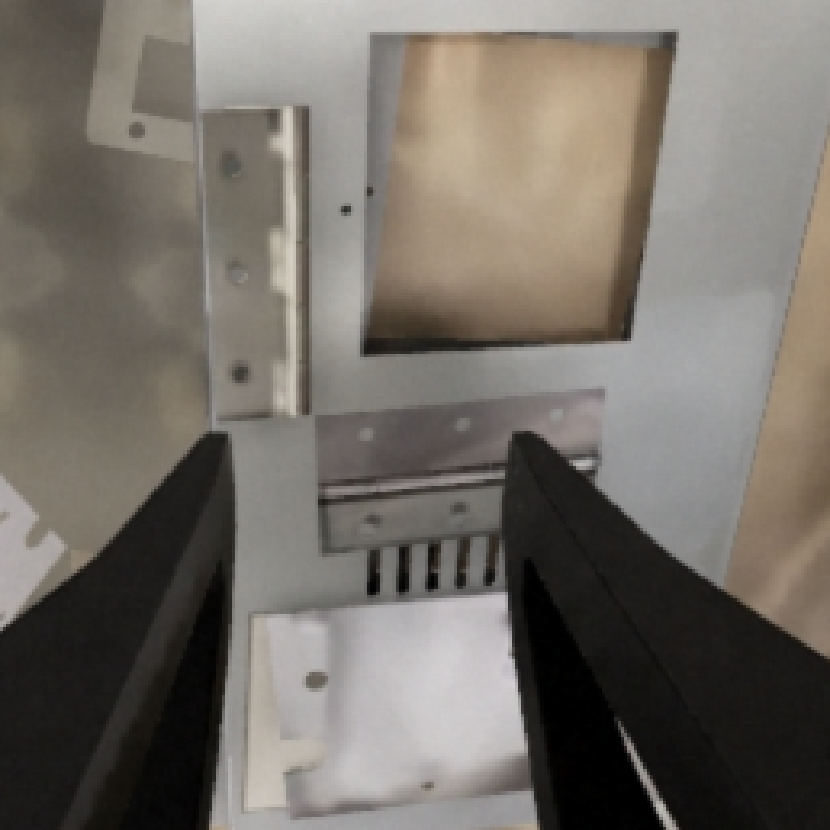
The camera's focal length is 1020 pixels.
> Guess the length of the folded hinge at (271, 194). I need it in millimetres. Reply in plain English.
That's around 70 mm.
> How wide does the hand have to open to take the folded hinge at (271, 194), in millimetres? Reply in plain English.
About 21 mm, judging by the image.
> Figure out whether the folded hinge at (271, 194) or the square plate at (429, 677) is nearer the camera. Reply in plain English.
The folded hinge is the nearer one.
